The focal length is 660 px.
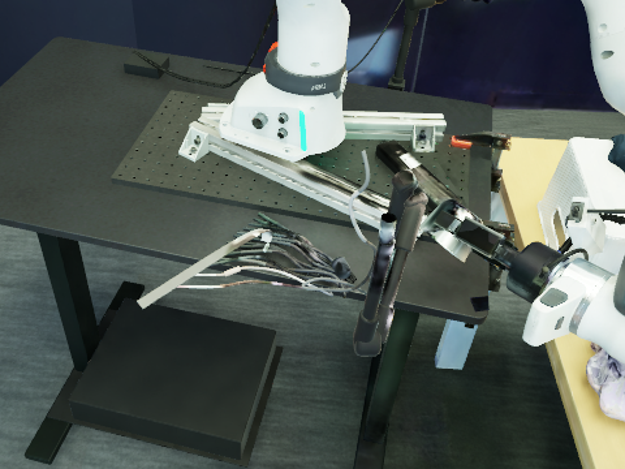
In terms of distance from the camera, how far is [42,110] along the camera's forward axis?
4.238ft

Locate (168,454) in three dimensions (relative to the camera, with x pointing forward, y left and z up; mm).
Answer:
(1676, 367, -560)

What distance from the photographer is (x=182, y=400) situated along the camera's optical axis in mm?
1643

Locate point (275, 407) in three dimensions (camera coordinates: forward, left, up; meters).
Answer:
(1.802, 0.101, -0.469)

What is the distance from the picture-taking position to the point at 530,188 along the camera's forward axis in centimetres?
138.1

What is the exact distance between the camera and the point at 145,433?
1644 millimetres

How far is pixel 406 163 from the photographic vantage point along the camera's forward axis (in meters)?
1.178

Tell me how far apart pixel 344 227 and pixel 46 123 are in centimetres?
62.4

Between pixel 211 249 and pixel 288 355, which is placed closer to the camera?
pixel 211 249

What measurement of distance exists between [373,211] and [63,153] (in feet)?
1.898

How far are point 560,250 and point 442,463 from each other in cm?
99.1

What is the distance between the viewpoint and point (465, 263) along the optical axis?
1061mm

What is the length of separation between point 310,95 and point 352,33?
5.907 ft

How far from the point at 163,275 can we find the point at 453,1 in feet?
5.187

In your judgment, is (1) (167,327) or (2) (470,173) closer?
(2) (470,173)

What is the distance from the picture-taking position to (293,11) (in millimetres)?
962

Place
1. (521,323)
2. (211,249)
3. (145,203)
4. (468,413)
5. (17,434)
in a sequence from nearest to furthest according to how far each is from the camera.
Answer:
1. (211,249)
2. (145,203)
3. (17,434)
4. (468,413)
5. (521,323)

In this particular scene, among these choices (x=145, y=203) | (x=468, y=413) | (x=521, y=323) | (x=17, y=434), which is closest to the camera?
(x=145, y=203)

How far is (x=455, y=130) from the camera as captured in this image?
133.8 cm

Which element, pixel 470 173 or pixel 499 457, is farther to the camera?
pixel 499 457

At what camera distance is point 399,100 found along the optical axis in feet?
4.617

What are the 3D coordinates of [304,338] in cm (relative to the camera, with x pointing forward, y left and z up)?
(198.5, 2.6, -30.9)

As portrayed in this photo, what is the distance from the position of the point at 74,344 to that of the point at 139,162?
2.447 feet
